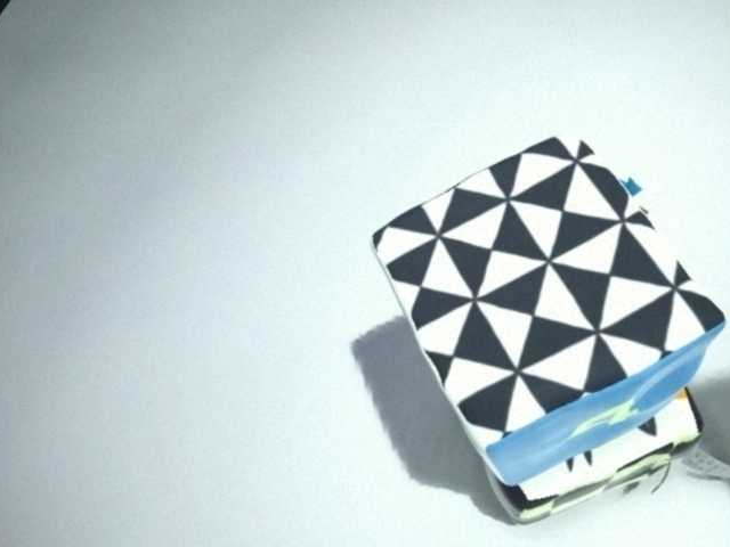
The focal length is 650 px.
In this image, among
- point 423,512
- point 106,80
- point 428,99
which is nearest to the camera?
point 423,512

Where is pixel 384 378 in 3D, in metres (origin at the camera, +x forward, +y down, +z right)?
(0.355, 0.058, 0.011)

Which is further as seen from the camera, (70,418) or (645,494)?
(70,418)

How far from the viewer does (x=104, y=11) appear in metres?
0.580

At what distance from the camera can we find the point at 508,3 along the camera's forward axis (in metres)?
0.458

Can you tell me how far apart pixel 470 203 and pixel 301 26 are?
0.353 meters

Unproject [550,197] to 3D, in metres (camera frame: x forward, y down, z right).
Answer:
(0.199, -0.023, 0.057)

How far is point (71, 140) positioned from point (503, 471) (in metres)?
0.444

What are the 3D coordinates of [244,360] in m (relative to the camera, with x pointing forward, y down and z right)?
(0.383, 0.052, -0.071)

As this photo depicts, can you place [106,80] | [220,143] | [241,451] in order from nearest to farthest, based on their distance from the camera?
[241,451], [220,143], [106,80]

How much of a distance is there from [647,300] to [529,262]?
1.34 inches

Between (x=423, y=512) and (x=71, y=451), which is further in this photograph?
(x=71, y=451)

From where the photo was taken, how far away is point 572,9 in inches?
17.34

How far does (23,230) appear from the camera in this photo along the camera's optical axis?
48.0cm

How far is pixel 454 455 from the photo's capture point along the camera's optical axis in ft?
1.071

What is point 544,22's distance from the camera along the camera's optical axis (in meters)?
0.442

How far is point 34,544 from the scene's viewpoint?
0.364m

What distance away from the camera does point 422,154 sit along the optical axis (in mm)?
418

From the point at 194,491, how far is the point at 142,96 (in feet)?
1.039

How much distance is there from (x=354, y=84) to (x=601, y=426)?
32.1cm

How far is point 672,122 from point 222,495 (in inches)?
13.18

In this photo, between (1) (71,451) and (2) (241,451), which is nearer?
(2) (241,451)

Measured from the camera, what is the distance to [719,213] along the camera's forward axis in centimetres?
34.8
